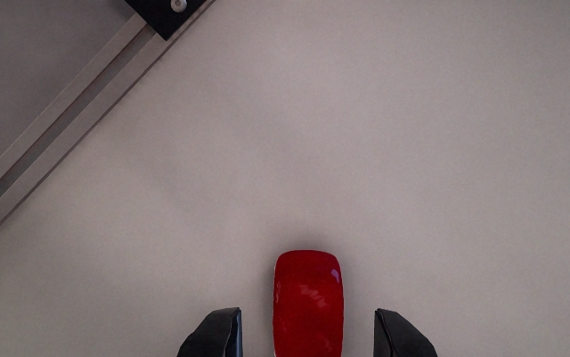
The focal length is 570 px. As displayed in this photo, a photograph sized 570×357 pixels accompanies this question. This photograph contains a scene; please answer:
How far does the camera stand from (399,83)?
0.831ft

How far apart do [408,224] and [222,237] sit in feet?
0.281

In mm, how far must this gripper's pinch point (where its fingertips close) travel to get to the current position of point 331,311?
30

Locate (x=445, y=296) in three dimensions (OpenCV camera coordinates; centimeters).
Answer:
(7.5, 5.5, 26.2)

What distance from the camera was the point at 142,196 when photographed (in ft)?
0.848

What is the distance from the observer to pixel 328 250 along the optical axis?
261 mm

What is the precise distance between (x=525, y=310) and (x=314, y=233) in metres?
0.104

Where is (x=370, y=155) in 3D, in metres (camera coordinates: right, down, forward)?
(0.039, -0.010, 0.256)

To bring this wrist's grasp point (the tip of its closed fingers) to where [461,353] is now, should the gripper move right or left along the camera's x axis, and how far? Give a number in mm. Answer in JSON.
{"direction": "right", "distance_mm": 76}

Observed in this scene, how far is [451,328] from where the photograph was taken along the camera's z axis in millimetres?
264

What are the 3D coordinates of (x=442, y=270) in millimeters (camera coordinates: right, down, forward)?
(73, 43, 261)

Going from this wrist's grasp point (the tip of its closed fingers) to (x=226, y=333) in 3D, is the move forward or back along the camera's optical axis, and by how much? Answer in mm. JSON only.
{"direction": "back", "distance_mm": 30}

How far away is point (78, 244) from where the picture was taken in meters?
0.261

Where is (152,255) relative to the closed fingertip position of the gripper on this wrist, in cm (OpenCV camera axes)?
(-6.8, -2.3, 5.2)

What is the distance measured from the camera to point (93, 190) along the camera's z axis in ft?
0.848

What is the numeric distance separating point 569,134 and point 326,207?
4.50 inches

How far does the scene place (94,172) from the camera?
0.845ft

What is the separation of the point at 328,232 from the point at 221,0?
114 millimetres

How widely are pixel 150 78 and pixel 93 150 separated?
4.2 cm

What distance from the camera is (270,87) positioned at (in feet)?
0.833

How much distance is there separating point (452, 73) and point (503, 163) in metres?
0.047

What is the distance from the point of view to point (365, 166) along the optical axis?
0.843ft
